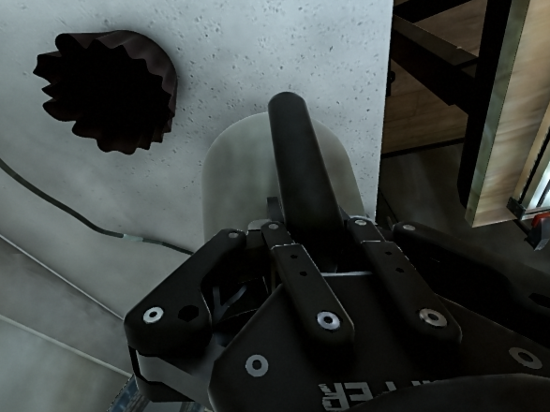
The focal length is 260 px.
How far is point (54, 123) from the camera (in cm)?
31.7
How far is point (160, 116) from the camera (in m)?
0.297
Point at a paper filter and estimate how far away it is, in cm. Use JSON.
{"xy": [84, 67], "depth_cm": 26.6}
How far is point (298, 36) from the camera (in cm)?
25.6
